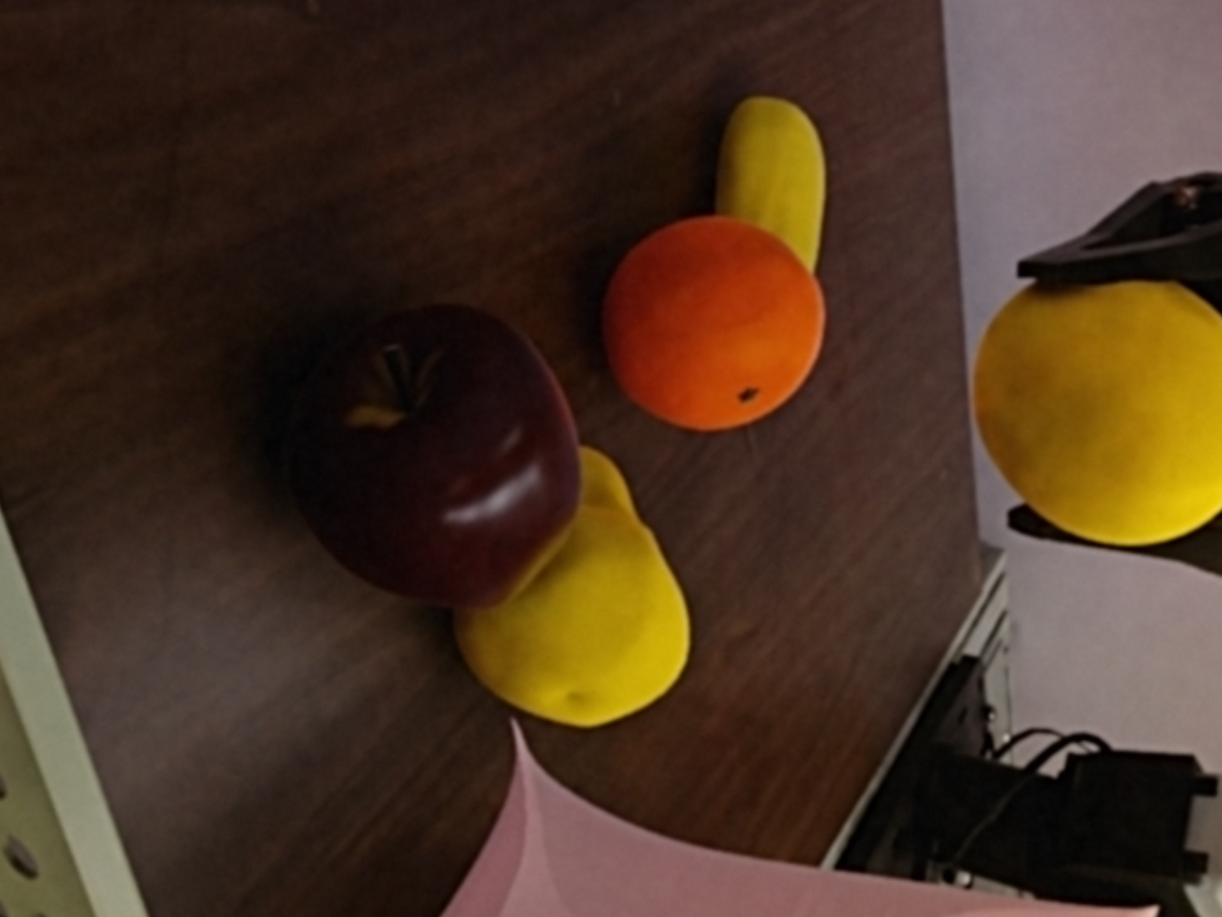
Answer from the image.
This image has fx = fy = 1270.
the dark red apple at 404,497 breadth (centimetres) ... 7.5
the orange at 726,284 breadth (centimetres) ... 7.2
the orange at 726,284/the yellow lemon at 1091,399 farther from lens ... orange
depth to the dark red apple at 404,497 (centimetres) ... 28.3
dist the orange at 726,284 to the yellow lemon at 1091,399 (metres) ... 0.132
